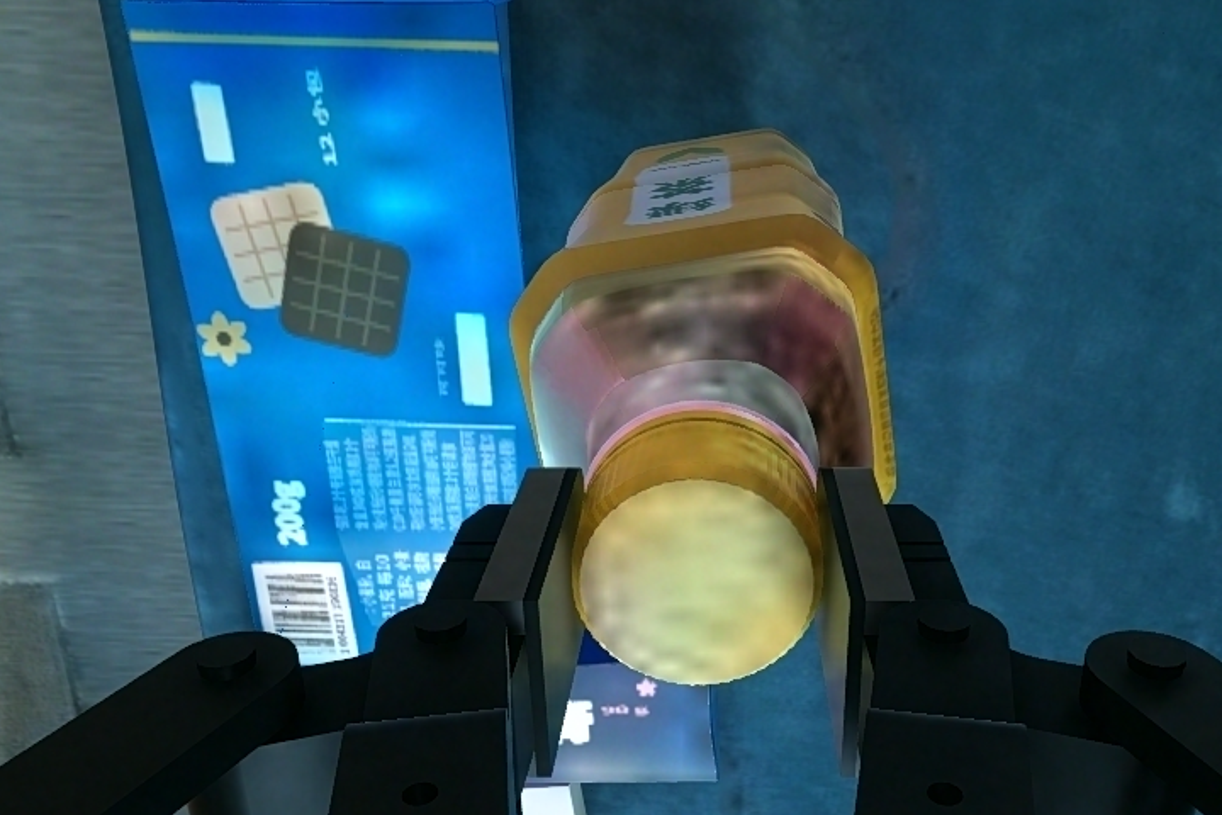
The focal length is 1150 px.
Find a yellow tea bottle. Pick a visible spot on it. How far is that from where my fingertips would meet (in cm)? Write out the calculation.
Where the fingertips would meet: at (699, 554), depth: about 14.8 cm
Yellow tea bottle: at (662, 321), depth: about 16.8 cm
Ahead = object depth - fingertip depth = 16.8 - 14.8 = 2.0 cm
Right of the fingertips: about -0.6 cm
Down from the fingertips: about -3.3 cm
Distance = sqrt(ahead^2 + right^2 + down^2) = sqrt(2.0^2 + (-0.6)^2 + (-3.3)^2) = 3.9 cm
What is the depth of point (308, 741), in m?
0.102
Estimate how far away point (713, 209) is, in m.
0.206
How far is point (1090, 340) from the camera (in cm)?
38.5
